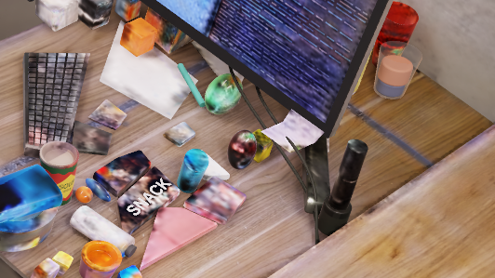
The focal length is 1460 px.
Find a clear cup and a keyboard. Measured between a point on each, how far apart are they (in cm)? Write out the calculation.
Clear cup: pixel (389, 78), depth ≈ 280.4 cm
Keyboard: pixel (47, 82), depth ≈ 259.3 cm
Difference across the image ≈ 63.3 cm
Depth difference = 280.4 - 259.3 = 21.1 cm
Distance = √(difference across the image² + depth difference²) = √(63.3² + 21.1²) = 66.7 cm
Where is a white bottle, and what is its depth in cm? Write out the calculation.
Location: (126, 242)
Edge pixels: (74, 213), (134, 252)
Span in pixels = √((134 - 74)² + (252 - 213)²) = 72 px
Physical span ≈ 11.7 cm
Depth = focal length × physical span / span in pixels = 1460 × 11.7 / 72 = 237.2 cm
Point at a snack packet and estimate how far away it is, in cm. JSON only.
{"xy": [158, 184], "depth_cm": 247.7}
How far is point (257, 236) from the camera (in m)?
2.46
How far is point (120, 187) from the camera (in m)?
2.45
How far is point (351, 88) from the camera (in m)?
2.43
